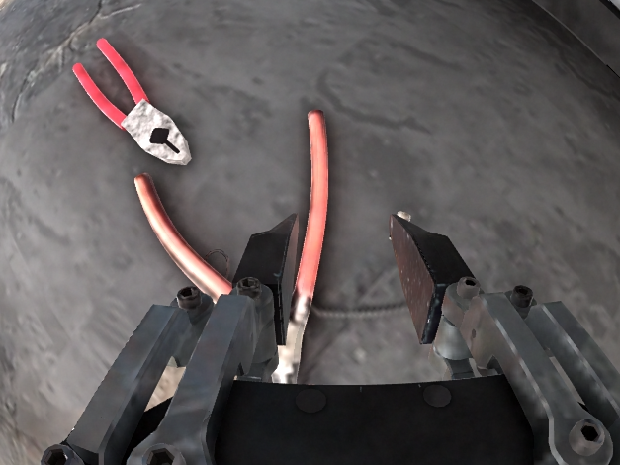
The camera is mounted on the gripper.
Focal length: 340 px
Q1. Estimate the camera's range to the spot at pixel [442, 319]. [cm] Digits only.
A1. 7.5

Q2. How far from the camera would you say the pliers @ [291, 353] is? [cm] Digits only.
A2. 18.5

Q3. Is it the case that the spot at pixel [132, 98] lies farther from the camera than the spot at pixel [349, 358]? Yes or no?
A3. yes

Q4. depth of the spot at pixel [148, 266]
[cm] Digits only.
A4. 21.6

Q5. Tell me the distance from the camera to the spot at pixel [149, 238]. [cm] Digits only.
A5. 21.9

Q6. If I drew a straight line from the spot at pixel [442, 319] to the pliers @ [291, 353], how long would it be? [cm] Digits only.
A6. 12.7

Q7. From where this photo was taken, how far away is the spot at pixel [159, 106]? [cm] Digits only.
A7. 23.8

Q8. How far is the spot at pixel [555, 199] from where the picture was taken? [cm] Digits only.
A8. 21.1

